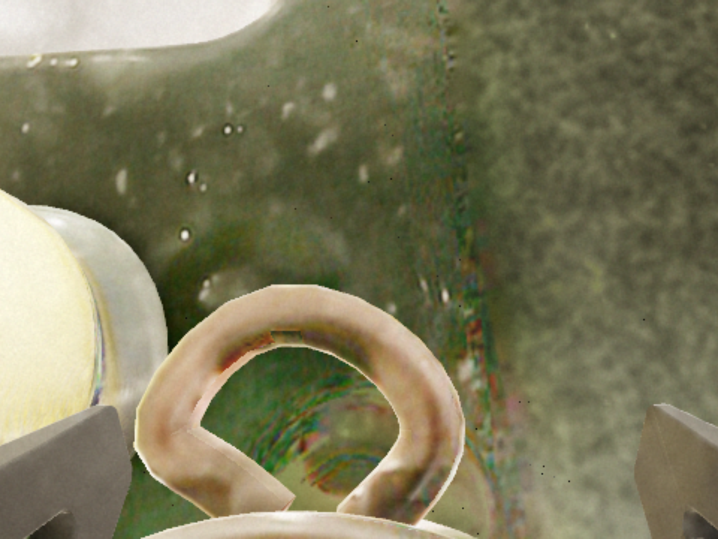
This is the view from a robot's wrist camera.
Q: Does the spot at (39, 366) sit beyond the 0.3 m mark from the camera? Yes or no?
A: No
